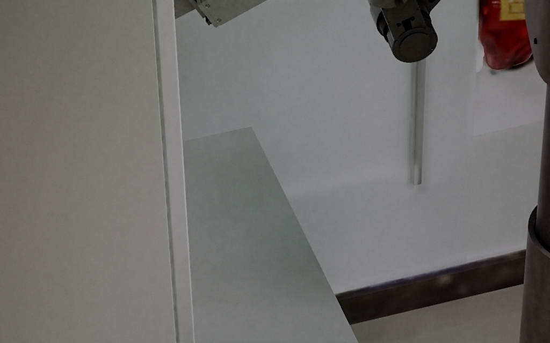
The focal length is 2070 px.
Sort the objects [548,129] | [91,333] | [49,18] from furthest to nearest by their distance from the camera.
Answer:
[548,129] > [91,333] > [49,18]

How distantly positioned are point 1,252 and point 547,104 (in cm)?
99.2

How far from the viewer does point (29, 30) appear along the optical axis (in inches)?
63.03

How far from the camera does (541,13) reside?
235.6 cm

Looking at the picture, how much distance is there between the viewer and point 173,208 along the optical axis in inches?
69.54

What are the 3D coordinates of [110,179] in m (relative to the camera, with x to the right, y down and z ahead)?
(-0.136, 0.006, 1.719)

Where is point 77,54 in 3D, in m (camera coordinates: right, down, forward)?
(-0.155, -0.092, 1.629)

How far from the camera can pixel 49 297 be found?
178.0 centimetres

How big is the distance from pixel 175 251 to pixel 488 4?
201.9 centimetres

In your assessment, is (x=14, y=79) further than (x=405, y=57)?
No

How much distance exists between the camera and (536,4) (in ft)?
7.839

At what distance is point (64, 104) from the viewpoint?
165.6 cm

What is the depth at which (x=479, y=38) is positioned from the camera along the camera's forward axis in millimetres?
3793

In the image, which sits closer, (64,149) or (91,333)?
(64,149)

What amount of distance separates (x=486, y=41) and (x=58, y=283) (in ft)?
6.923

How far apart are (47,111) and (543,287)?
1.168 metres

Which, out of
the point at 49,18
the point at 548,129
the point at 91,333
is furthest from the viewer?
the point at 548,129

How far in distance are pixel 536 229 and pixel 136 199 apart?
1.042 meters

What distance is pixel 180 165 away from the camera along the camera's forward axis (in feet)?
5.704

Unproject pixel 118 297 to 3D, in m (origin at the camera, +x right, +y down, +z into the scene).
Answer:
(-0.136, 0.110, 1.804)

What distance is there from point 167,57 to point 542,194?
1.053m

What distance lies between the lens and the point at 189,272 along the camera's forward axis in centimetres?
181.9
